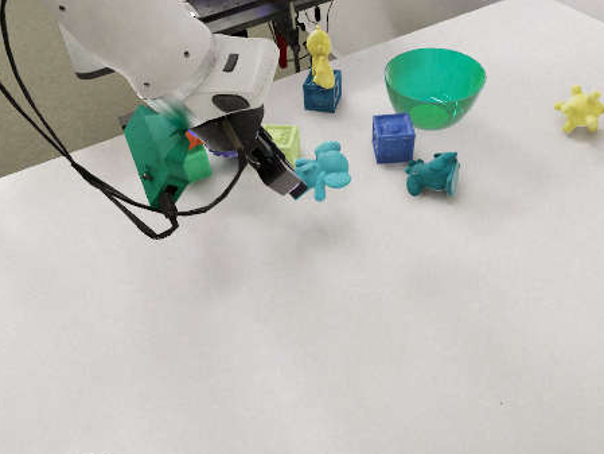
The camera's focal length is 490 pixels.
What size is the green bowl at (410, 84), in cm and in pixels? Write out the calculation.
Actual span ≈ 13.8 cm
Edges: (386, 89), (482, 89)
Span in the image = 482 - 386 = 96 px
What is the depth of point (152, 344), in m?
0.571
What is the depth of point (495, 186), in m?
0.694
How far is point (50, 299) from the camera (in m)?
0.628
